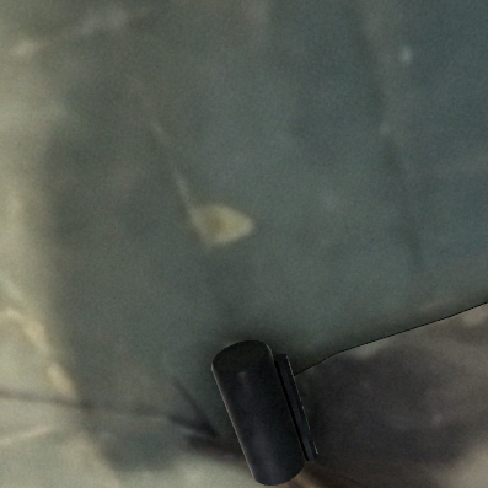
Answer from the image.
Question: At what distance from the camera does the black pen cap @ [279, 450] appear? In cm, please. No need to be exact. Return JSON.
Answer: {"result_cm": 12}

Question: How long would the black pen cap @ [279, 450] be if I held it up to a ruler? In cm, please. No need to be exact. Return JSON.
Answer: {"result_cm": 3}

